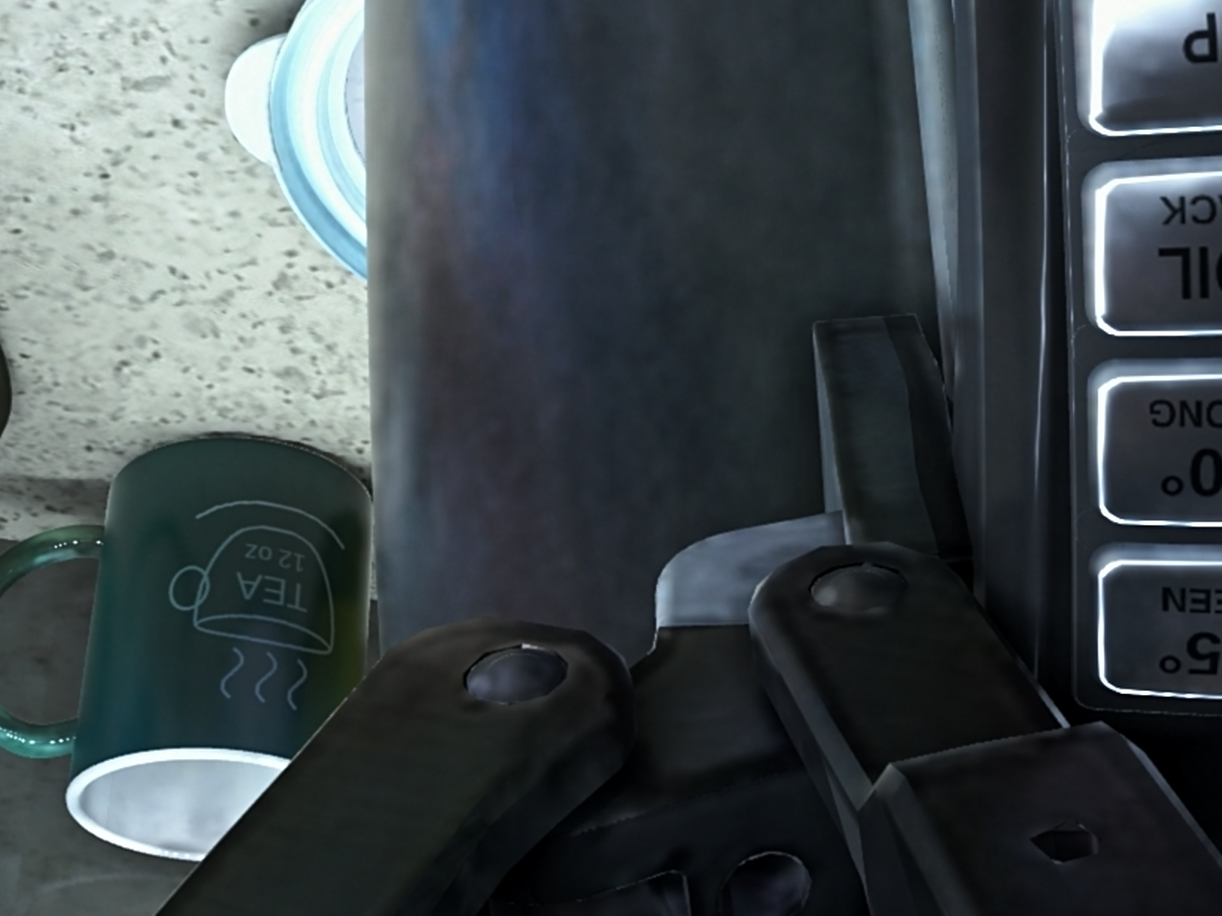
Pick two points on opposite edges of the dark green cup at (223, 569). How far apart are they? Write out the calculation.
Actual span ≈ 11.9 cm
Endpoints: (55, 756), (325, 457)
Span in pixels = √((325 − 55)² + (756 − 457)²) = 403 px
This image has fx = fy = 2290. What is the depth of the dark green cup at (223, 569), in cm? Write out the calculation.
Depth = focal length × actual span ÷ span in pixels = 2290 × 11.9 ÷ 403 = 67.6 cm
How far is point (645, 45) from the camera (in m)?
0.199
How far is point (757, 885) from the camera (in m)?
0.127
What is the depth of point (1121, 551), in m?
0.118
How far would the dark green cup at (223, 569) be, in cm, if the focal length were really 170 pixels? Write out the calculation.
Depth = focal length × actual span ÷ span in pixels = 170 × 11.9 ÷ 403 = 5.0 cm
